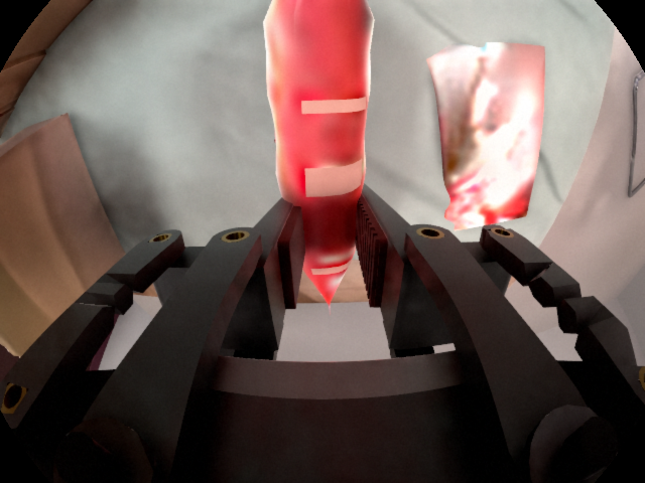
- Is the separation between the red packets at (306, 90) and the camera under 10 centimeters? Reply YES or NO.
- YES
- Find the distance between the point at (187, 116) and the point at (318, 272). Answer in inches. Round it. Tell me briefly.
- The 3D distance between the point at (187, 116) and the point at (318, 272) comes to 6 inches.
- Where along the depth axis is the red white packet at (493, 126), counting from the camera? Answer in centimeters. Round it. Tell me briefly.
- The red white packet at (493, 126) sits 15 centimeters from the camera.
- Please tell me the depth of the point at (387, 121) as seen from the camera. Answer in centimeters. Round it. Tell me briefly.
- From where the picture was taken, the point at (387, 121) is about 17 centimeters away.
